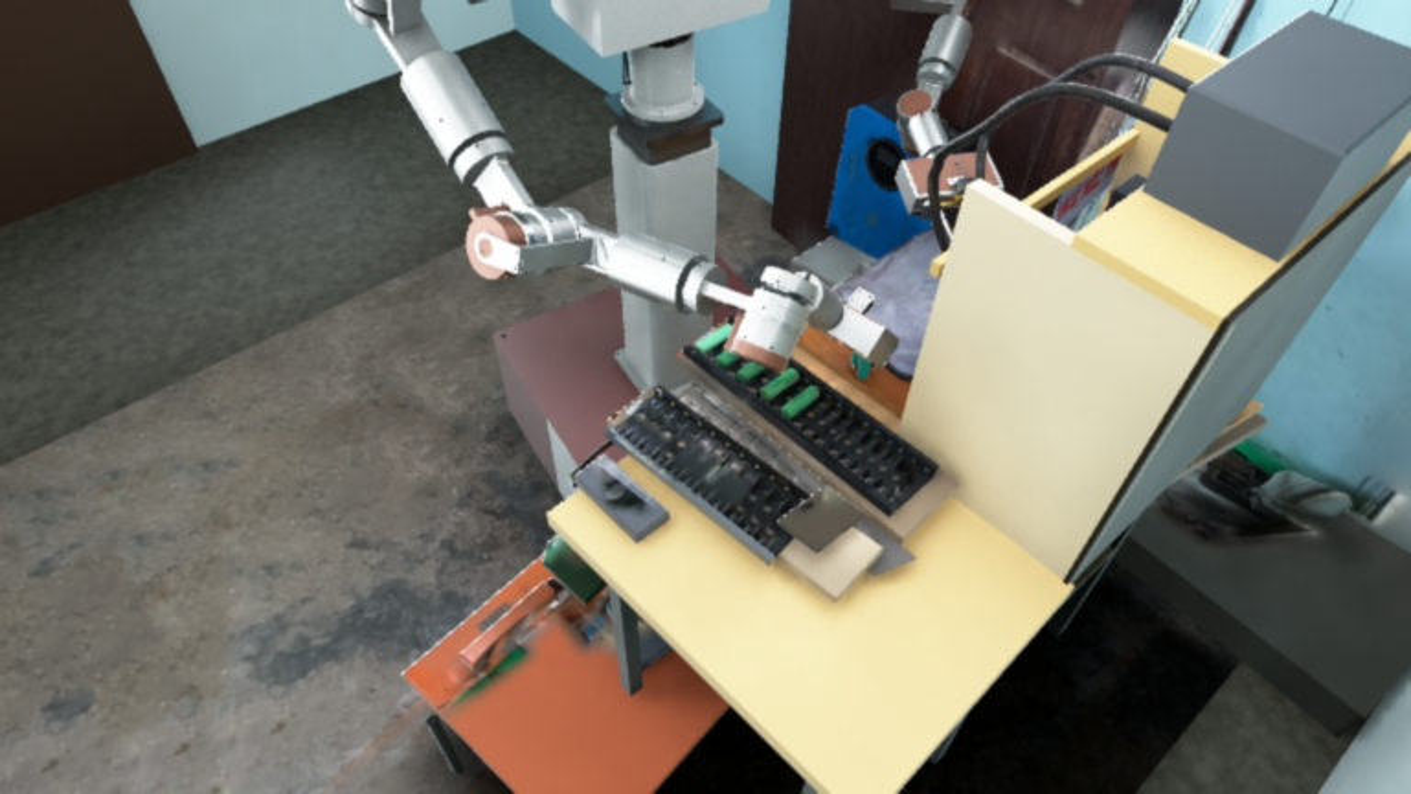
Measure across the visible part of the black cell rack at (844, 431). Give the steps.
True size ≈ 11.6 cm
Opposite edges: (790, 455), (840, 393)
Apparent size = √((840 − 790)² + (455 − 393)²) = 80 px
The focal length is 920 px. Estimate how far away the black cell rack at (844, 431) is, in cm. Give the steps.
Distance = focal length × true size / apparent size = 920 × 11.6 / 80 = 133.4 cm
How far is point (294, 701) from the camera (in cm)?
179.5
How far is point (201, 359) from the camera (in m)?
2.388
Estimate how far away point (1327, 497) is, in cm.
180.0
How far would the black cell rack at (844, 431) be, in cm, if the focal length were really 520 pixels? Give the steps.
Distance = focal length × true size / apparent size = 520 × 11.6 / 80 = 75.4 cm
